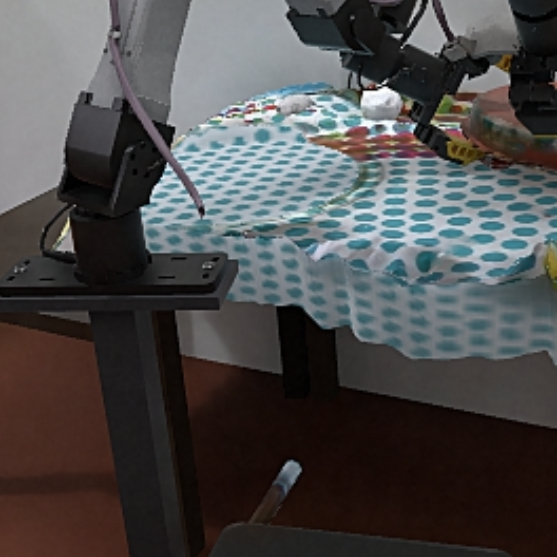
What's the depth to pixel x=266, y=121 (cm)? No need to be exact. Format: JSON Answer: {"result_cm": 133}
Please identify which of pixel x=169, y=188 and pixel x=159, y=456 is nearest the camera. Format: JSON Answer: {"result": "pixel x=159, y=456"}
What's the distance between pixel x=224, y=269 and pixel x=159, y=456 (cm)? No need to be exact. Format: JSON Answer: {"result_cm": 20}
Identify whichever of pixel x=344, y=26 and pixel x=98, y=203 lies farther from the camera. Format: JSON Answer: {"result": "pixel x=344, y=26"}
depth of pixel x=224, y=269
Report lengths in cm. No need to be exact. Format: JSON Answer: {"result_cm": 88}
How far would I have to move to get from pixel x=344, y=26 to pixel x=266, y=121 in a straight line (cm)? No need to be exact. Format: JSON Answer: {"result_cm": 35}
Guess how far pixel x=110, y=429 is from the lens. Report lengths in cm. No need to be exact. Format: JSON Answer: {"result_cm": 94}
